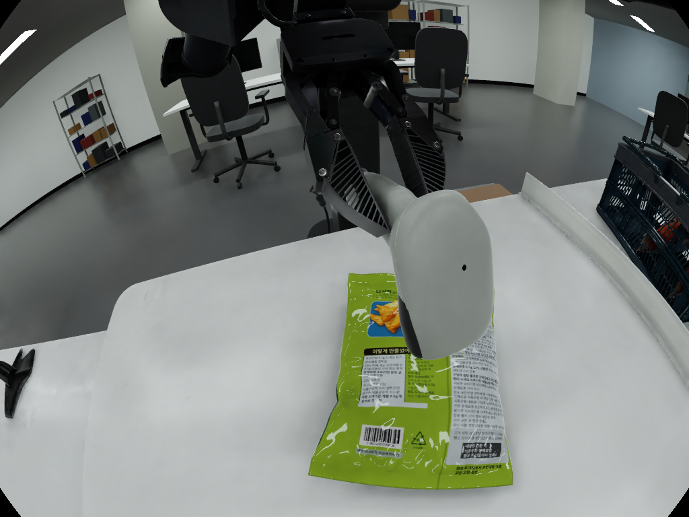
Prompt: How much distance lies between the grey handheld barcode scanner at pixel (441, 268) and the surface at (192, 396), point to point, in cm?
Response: 28.8cm

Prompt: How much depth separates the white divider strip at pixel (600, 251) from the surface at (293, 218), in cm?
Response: 147.8cm

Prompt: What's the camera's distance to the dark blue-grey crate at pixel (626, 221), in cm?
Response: 33.2cm

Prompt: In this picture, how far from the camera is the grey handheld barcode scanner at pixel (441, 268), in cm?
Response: 13.6cm

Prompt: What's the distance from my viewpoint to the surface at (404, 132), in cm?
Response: 18.5cm

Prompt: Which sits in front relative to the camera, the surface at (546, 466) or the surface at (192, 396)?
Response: the surface at (546, 466)

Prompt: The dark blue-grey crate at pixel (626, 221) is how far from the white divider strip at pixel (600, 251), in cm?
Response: 12.2cm

